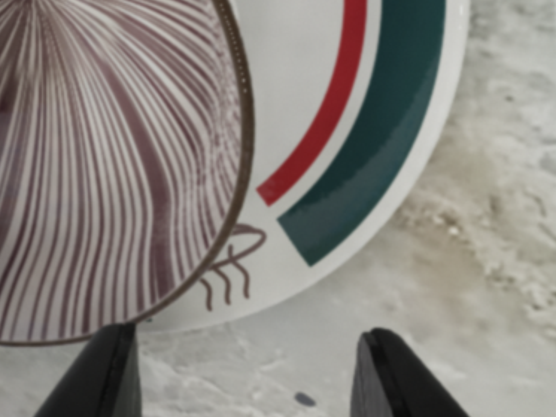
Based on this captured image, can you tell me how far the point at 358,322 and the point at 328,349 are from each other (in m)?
0.01

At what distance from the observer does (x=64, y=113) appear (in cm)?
21.7

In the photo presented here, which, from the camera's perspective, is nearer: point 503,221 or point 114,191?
point 114,191

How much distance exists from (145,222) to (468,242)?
0.272 ft

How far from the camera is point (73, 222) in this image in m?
0.21

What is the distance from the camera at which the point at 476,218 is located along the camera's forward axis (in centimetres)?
24.0

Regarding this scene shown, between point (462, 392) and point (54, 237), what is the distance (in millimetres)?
120

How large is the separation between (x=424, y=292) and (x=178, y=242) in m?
0.09

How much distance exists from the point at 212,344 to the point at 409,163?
94 millimetres

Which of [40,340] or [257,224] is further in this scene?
[257,224]

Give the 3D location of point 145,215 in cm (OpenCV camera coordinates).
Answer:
(-2.6, 0.1, 20.3)

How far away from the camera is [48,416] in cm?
9.4

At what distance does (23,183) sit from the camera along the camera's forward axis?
218mm

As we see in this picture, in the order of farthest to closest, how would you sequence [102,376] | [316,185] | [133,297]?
[316,185], [133,297], [102,376]

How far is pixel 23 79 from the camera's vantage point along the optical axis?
0.22 meters

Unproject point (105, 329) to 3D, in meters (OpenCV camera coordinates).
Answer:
(-0.020, 0.014, 0.116)

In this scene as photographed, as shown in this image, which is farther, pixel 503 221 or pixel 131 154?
pixel 503 221

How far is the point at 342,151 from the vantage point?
0.720 feet

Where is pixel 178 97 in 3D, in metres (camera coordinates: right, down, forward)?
(-0.019, -0.022, 0.199)

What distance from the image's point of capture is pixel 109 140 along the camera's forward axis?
0.698ft

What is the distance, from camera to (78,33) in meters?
0.21

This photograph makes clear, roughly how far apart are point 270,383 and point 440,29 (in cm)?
12.5

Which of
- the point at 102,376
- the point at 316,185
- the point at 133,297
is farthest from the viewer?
the point at 316,185
